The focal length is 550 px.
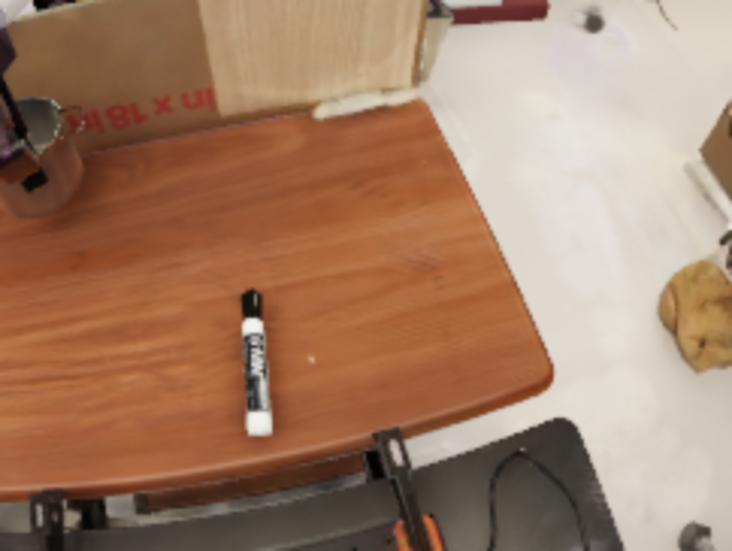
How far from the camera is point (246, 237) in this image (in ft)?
1.582

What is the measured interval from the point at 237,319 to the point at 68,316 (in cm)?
15.3

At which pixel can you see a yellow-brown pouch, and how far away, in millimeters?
(712, 316), 1203 millimeters

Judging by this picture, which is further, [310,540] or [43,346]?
[43,346]

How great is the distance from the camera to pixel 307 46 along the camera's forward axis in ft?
1.645

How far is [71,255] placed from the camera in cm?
45.8

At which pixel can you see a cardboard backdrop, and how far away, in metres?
(98, 56), 0.434 metres

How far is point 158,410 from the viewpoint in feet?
1.317

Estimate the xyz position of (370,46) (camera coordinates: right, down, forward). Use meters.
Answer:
(0.007, -0.232, 0.524)

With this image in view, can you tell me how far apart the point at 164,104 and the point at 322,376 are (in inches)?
12.40

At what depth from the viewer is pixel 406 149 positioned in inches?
21.39

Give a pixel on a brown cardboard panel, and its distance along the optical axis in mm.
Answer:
(355, 43), 515 mm

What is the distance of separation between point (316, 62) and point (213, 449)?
378 millimetres

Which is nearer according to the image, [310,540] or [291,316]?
[310,540]

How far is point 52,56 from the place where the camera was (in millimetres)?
416

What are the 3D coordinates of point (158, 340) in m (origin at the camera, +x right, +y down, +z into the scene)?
(-0.169, 0.058, 0.429)

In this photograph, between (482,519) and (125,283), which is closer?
(482,519)

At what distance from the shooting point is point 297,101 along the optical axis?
55.8 cm

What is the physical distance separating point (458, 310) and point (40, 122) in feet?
1.379

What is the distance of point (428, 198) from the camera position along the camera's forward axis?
0.516 m
